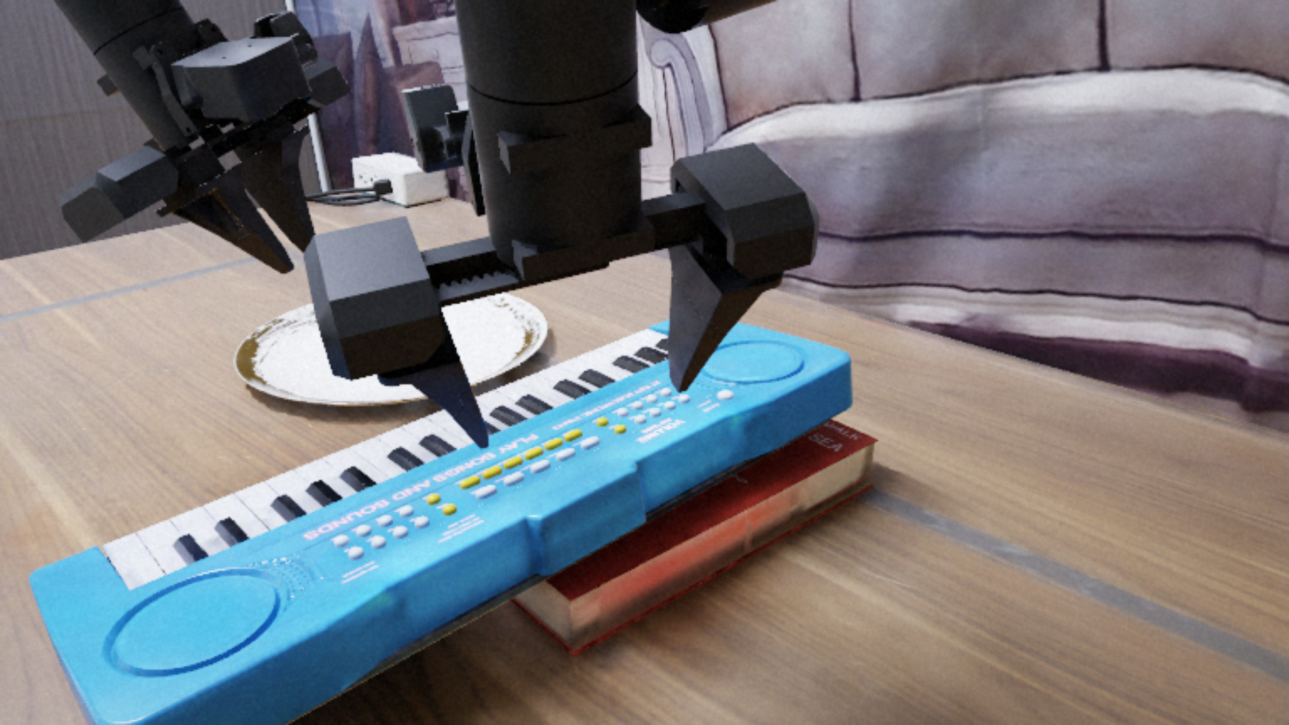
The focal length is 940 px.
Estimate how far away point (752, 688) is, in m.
0.446
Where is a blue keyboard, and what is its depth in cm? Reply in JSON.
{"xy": [227, 623], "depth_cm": 37.9}
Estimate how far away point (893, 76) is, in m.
0.765
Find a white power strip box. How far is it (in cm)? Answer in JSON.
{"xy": [405, 187], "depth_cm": 125.5}
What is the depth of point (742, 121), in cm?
90.5
